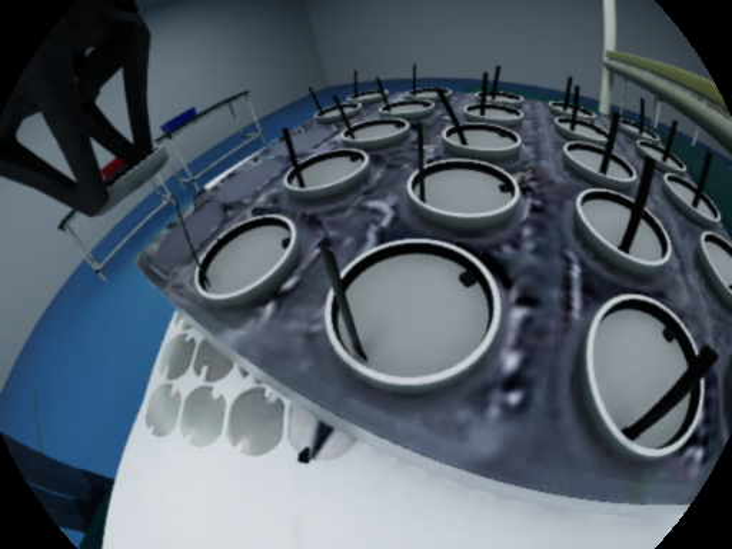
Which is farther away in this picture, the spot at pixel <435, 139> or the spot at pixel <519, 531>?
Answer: The spot at pixel <435, 139>.
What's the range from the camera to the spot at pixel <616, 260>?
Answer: Roughly 2.6 inches.
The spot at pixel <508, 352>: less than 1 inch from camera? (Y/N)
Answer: N.
